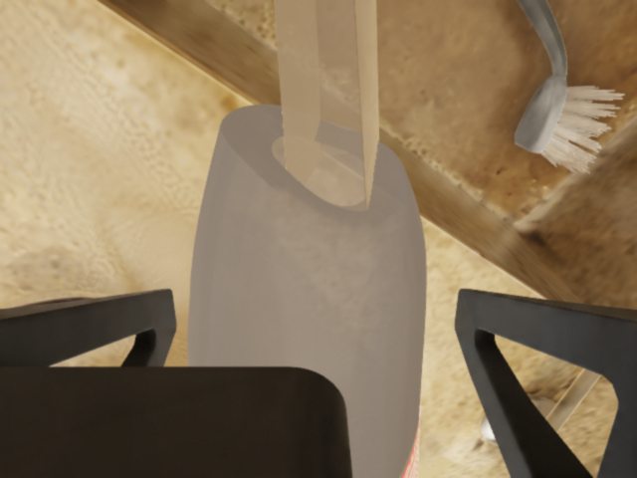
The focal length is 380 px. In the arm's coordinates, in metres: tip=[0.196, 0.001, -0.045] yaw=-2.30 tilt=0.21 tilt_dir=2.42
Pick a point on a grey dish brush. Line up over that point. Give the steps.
Grey dish brush: at (556, 92)
Going straight down, the gripper lands at: (316, 226)
Gap right in the picture ≈ 0.154 m
Gap up in the picture ≈ 0.038 m
Picture right, in the arm's axes = (cos(yaw), sin(yaw)) = (cos(-2.30), sin(-2.30)) = (-0.666, -0.746)
Picture up, in the arm's axes = (-sin(yaw), cos(yaw)) = (0.746, -0.666)
Move = gap right × picture right + gap up × picture up = 0.154 × (-0.666, -0.746) + 0.038 × (0.746, -0.666) = (-0.074, -0.140) m
Goal = tip + move = (0.196, 0.001) + (-0.074, -0.140) = (0.122, -0.139) m
Distance to move = √((-0.074)² + (-0.140)²) = 0.158 m
Lined up before the move (within 0.02 m)? 0.158 ≥ 0.02, so no
